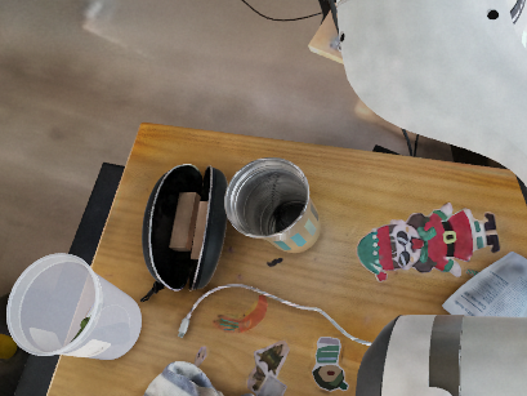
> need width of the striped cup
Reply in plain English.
My estimate is 4.7 inches.
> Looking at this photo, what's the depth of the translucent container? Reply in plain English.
35.8 inches.
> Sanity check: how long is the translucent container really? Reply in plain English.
Around 6.3 inches long.
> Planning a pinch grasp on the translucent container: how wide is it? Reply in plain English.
Close to 4.4 inches.
